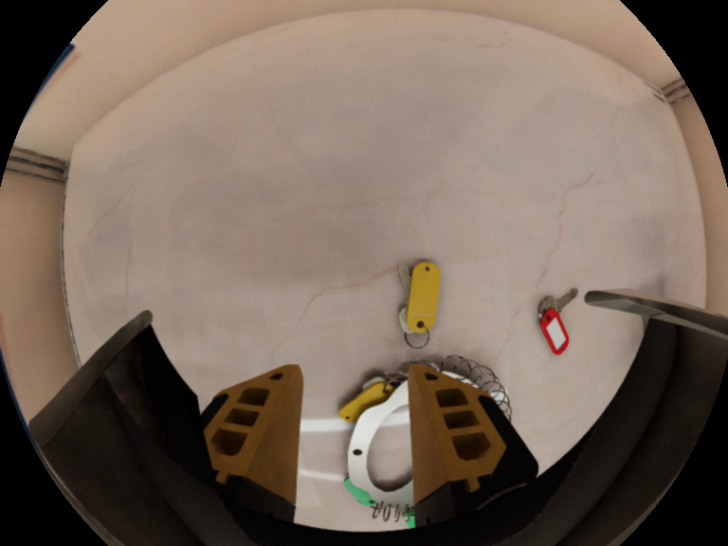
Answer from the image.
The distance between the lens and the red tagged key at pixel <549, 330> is one hundred seventy-nine millimetres.
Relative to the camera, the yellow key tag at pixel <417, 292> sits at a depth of one hundred seventy-nine millimetres.
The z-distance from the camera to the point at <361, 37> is one hundred seventy-seven millimetres.
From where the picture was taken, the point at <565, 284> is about one hundred eighty-two millimetres away.
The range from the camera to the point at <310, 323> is one hundred eighty-eight millimetres.
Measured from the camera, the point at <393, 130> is one hundred eighty-one millimetres away.
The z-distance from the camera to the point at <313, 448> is one hundred ninety-three millimetres.
